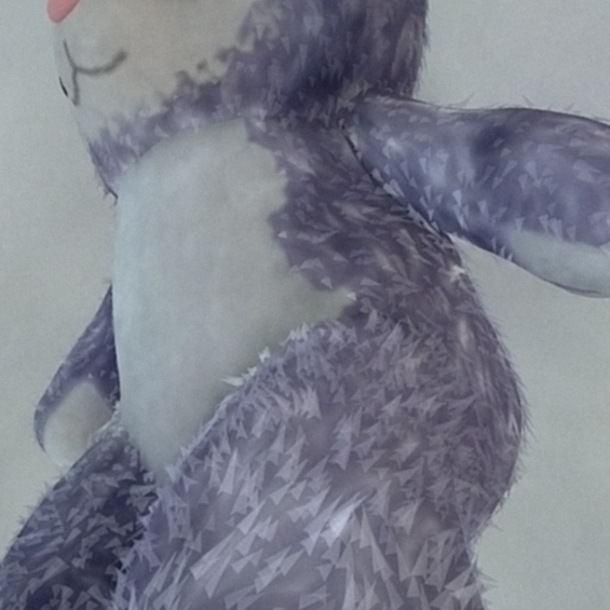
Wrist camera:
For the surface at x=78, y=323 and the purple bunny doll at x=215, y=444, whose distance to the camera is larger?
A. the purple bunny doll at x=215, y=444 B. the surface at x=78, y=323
B
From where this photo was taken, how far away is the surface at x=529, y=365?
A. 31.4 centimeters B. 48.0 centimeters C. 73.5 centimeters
A
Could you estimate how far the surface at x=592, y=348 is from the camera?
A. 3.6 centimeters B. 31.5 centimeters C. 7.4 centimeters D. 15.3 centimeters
B
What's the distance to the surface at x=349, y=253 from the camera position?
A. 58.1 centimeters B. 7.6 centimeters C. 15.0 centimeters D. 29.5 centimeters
C
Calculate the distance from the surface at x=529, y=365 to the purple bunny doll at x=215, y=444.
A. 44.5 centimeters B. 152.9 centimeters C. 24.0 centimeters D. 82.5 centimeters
C
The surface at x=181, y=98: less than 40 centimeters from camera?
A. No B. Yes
B
